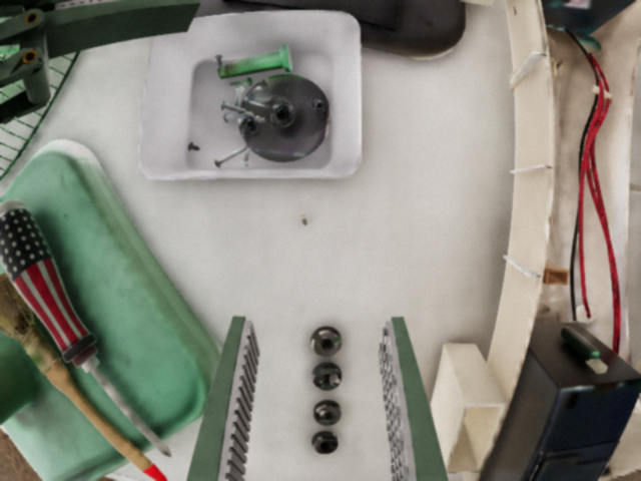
[request] What distance is the wooden brush at x=28, y=337 from the camera at?
(A) 5.7 in (B) 2.8 in (C) 1.4 in
[reply] A
[request] How far is the red white blue patterned screwdriver at x=33, y=274 from where the picture was taken?
(A) 5.2 in (B) 2.9 in (C) 1.6 in
[reply] A
[request] Work out how far the red white blue patterned screwdriver at x=33, y=274 is from the wooden brush at x=28, y=337.
(A) 2.1 in (B) 1.2 in
[reply] A
